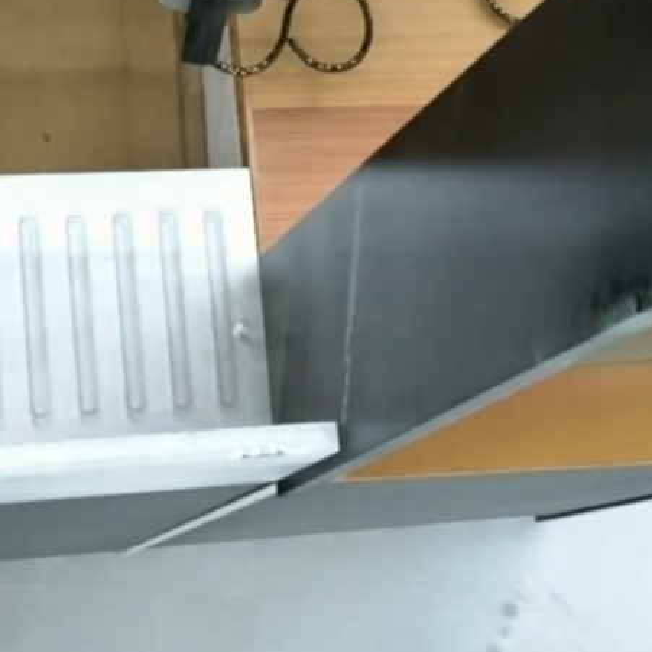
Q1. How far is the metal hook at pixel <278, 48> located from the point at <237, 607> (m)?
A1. 0.65 m

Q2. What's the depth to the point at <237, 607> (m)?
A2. 1.17 m

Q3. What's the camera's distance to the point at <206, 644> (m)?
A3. 1.16 m

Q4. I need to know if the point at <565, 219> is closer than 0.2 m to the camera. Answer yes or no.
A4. No

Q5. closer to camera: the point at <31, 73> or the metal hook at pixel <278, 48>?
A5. The metal hook at pixel <278, 48>

